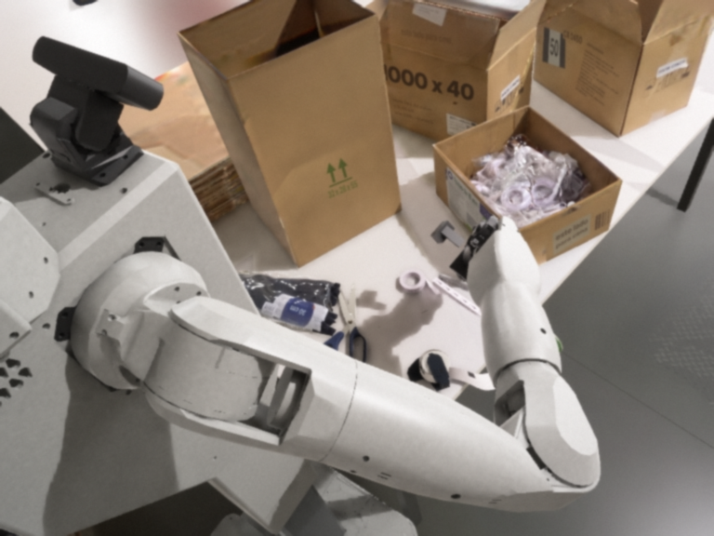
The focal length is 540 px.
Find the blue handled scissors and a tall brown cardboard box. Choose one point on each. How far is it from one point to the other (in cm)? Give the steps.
Blue handled scissors: pixel (350, 312), depth ≈ 128.1 cm
Tall brown cardboard box: pixel (325, 190), depth ≈ 128.1 cm
Offset across the image ≈ 29.6 cm
Depth offset = 128.1 - 128.1 = 0.0 cm
Distance = √(offset across the image² + depth offset²) = √(29.6² + 0.0²) = 29.6 cm
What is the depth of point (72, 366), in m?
0.568
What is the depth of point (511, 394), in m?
0.729
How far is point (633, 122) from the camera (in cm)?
148.4
